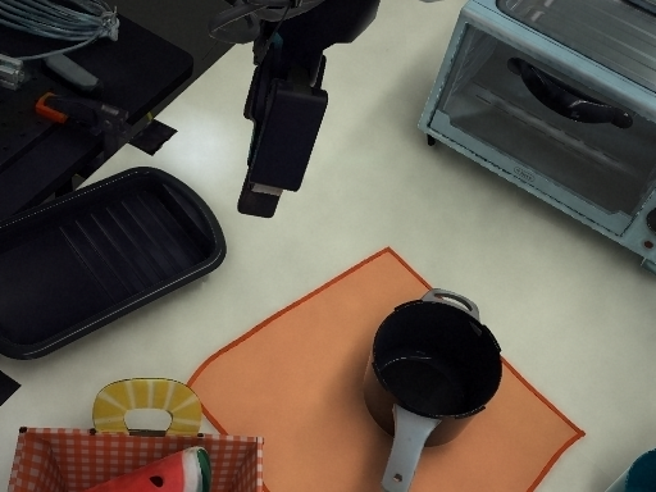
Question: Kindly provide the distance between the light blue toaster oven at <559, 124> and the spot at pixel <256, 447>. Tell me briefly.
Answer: 0.478 m

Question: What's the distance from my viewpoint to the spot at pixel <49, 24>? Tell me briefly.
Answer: Close to 1.051 m.

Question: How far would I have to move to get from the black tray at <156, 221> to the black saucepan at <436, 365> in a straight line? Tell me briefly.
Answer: Around 0.322 m.

